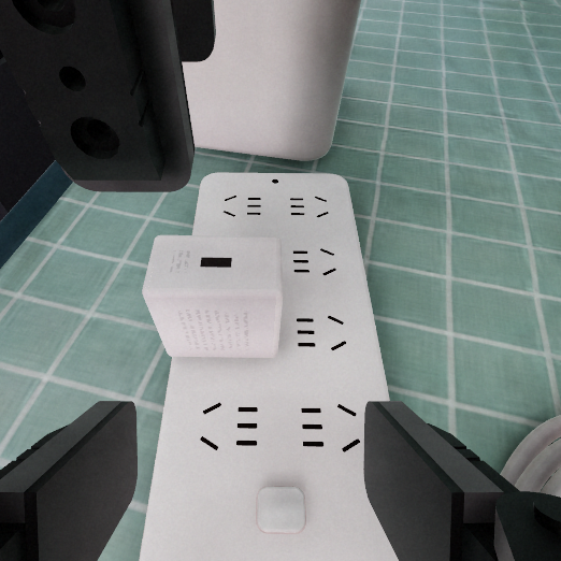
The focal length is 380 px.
how far away is the white plug adapter @ column 245, row 304 from the camera in this shot
In mm, please. Just the number.

129

Of the two, the spot at pixel column 100, row 436 and the spot at pixel column 468, row 230, which is closest to the camera?

spot at pixel column 100, row 436

camera to the spot at pixel column 391, row 443 distance pls
In mm, please. Just the number.

69

what depth is the spot at pixel column 28, row 286 at
In mm, please. Just the number.

212

Is the spot at pixel column 231, row 113 at a shallower depth than the spot at pixel column 427, row 88? Reply YES or NO.

YES

Check whether the distance from the camera to the spot at pixel column 393, row 302 exceeds 300 millimetres. Reply YES or NO.

NO

How long would a straight line from the spot at pixel column 28, row 286 to the white plug adapter @ column 245, row 304 be? In mm, please. Just the number.

157

